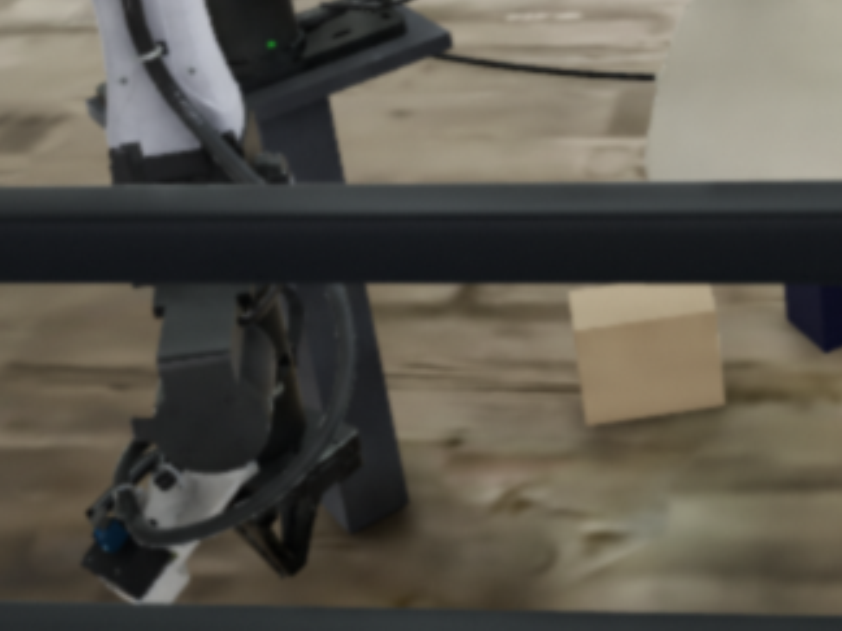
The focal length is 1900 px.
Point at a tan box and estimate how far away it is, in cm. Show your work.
Pixel: (653, 338)
Endpoints: (577, 358), (719, 339)
Size in pixels = sqrt((719 - 577)**2 + (358 - 339)**2) = 143 px
Physical size ~ 11.1 cm
Depth = focal length * physical size / size in pixels = 1900 * 11.1 / 143 = 147.5 cm
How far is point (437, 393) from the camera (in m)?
1.554
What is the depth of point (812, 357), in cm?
155.3
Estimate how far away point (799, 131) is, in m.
1.216
